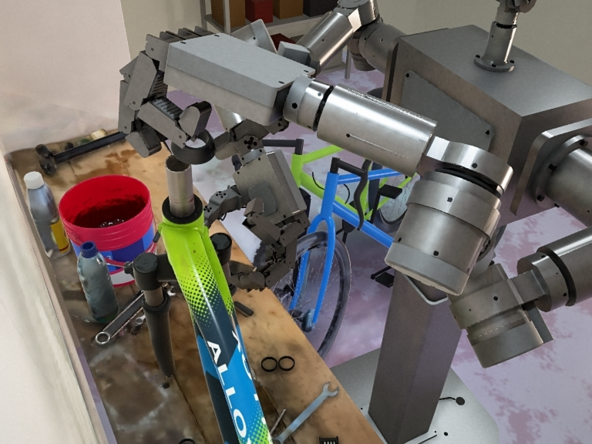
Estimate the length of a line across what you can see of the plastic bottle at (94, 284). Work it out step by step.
Actual size ~ 5.9 cm
Edges: (83, 288), (111, 280)
Apparent size = sqrt((111 - 83)**2 + (288 - 280)**2) = 29 px
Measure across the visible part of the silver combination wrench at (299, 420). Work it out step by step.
Actual size ~ 14.3 cm
Edges: (279, 441), (329, 391)
Apparent size = sqrt((329 - 279)**2 + (441 - 391)**2) = 71 px
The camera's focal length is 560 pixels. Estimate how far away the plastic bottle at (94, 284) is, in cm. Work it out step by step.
Distance = focal length * actual size / apparent size = 560 * 5.9 / 29 = 113.9 cm
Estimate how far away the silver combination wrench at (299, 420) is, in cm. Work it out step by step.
Distance = focal length * actual size / apparent size = 560 * 14.3 / 71 = 112.8 cm
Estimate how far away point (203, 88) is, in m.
0.459
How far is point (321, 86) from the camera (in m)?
0.464
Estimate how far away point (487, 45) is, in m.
0.916
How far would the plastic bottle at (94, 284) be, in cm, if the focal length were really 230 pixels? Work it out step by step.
Distance = focal length * actual size / apparent size = 230 * 5.9 / 29 = 46.8 cm
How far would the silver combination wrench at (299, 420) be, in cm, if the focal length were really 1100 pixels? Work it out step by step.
Distance = focal length * actual size / apparent size = 1100 * 14.3 / 71 = 221.5 cm
